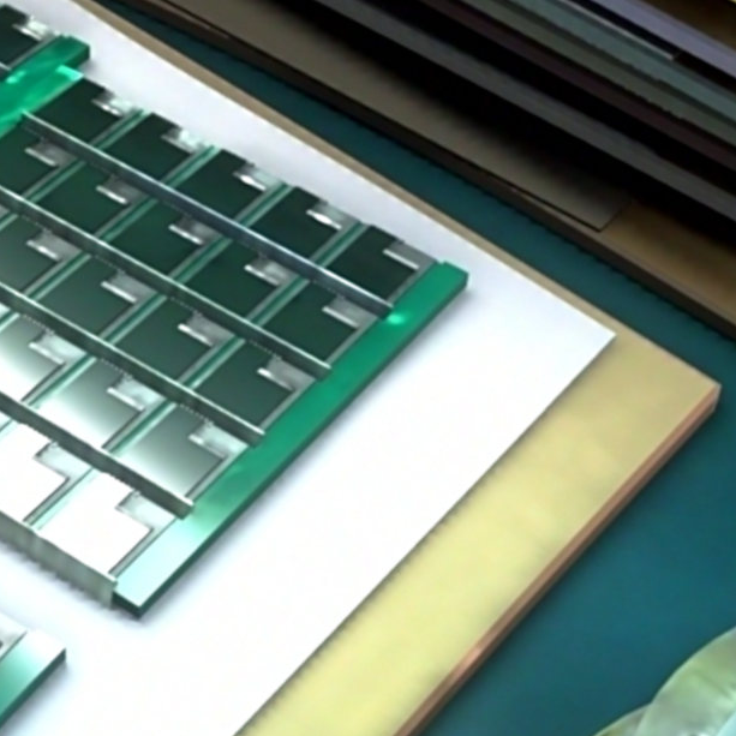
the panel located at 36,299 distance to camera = 37.0cm.
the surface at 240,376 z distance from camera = 35.9cm.
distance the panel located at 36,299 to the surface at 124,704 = 9.0cm.
